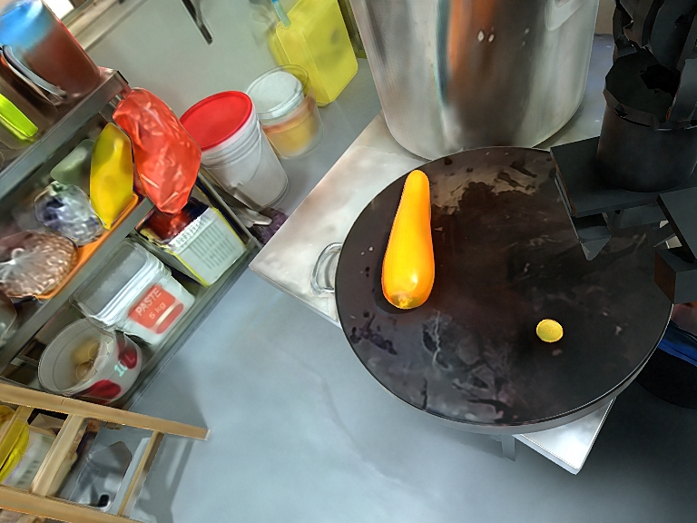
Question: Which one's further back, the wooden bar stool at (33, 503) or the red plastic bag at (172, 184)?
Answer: The red plastic bag

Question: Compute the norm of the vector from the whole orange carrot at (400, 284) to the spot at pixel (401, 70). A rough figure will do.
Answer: 27 centimetres

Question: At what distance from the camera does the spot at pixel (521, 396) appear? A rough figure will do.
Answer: 41 centimetres

